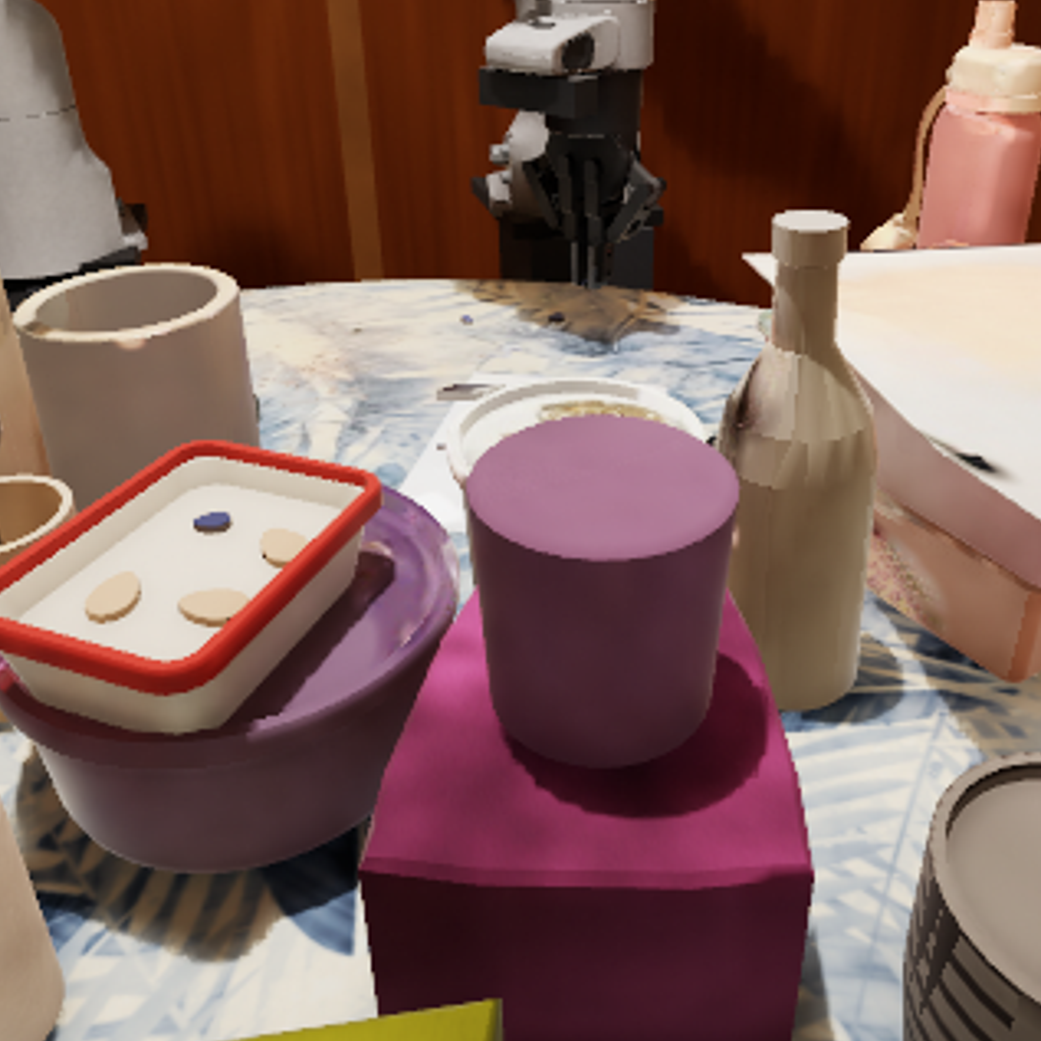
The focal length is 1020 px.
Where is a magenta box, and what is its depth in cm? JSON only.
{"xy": [451, 871], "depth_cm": 28.8}
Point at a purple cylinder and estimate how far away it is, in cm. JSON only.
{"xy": [612, 628], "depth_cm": 28.9}
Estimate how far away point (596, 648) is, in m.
0.292
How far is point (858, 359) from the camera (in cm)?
45.9
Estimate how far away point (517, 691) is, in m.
0.314
